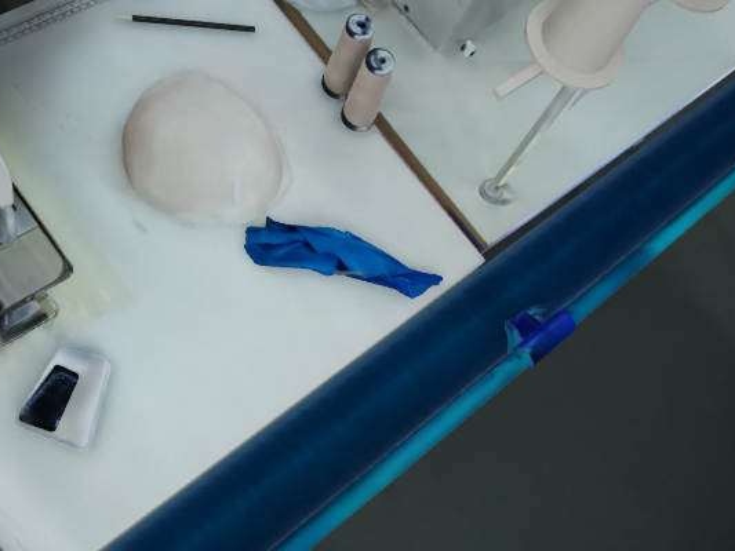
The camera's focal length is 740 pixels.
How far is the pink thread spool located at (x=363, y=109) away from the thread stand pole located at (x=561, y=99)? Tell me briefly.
About 234 millimetres apart.
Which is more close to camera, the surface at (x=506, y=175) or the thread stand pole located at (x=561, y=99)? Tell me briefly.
It's the thread stand pole located at (x=561, y=99).
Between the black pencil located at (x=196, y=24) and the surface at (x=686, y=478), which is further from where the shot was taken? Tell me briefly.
The surface at (x=686, y=478) is further away.
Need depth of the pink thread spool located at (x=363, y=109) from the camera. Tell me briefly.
It's 847 millimetres away.
